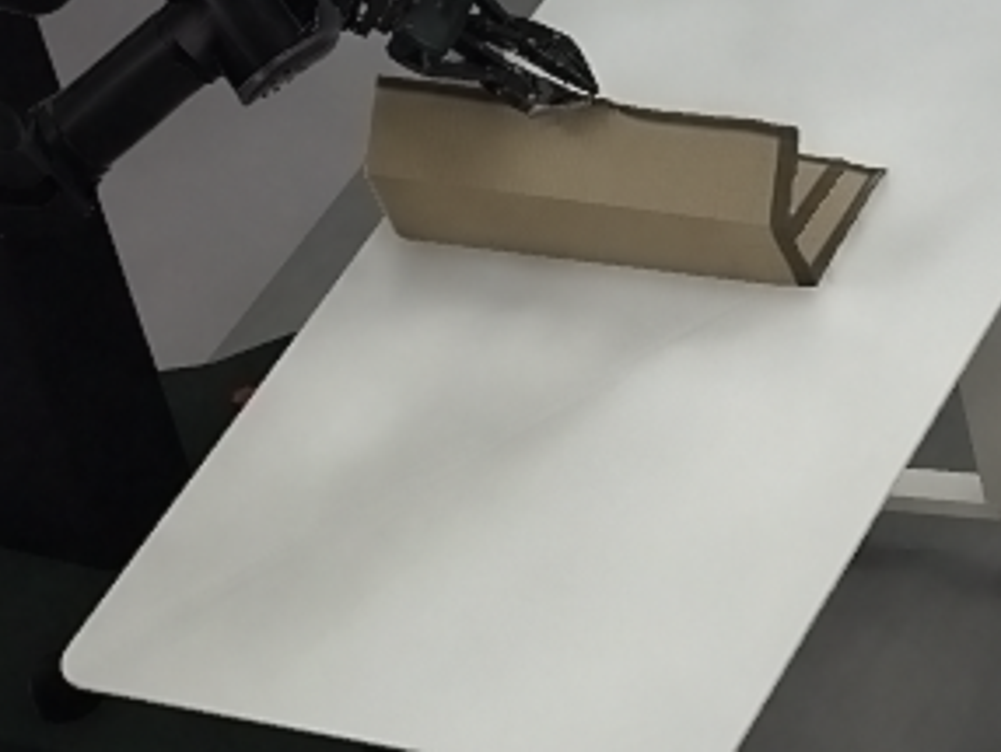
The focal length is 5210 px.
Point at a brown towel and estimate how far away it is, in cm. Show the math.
Position in the image: (575, 180)
Opposite edges: (368, 151), (860, 212)
Span in pixels = sqrt((860 - 368)**2 + (212 - 151)**2) = 496 px
Real span ~ 42.5 cm
Depth = focal length * real span / span in pixels = 5210 * 42.5 / 496 = 446.4 cm
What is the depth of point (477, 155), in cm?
442.7
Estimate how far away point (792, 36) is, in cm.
465.8
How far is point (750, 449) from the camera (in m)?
4.213
